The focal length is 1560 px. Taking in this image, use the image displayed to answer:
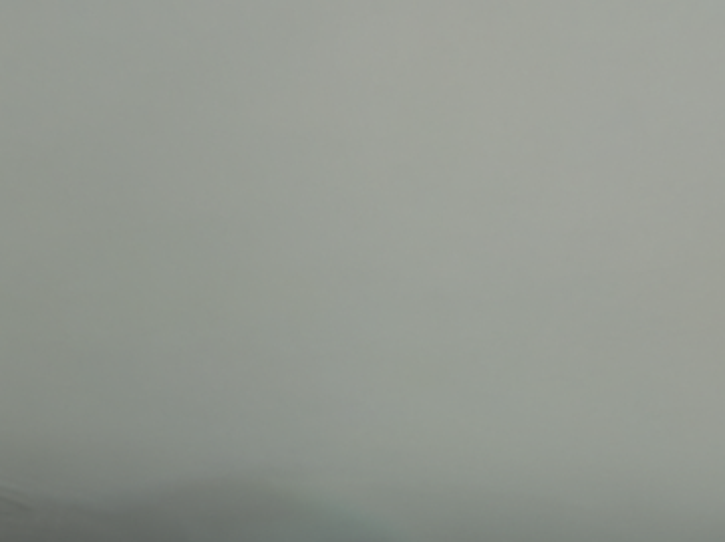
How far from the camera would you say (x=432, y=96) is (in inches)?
10.47

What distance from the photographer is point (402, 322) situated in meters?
0.305

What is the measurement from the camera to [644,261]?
0.937 feet

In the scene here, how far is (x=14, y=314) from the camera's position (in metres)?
0.317

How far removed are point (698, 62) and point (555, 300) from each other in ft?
0.200

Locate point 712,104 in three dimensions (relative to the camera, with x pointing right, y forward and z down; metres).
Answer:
(0.059, 0.259, -0.028)

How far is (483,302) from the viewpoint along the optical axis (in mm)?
298

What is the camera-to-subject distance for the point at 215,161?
283mm

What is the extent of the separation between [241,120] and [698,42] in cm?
8.0

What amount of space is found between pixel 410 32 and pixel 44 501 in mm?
158

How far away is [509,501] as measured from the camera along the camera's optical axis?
13.38 inches

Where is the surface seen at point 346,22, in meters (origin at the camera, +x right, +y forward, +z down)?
(-0.002, 0.258, -0.040)

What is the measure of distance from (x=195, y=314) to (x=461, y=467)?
0.221 feet

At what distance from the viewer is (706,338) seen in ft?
0.976

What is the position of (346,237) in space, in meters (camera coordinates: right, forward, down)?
(-0.003, 0.291, -0.006)

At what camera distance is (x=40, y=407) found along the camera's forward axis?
1.105 feet
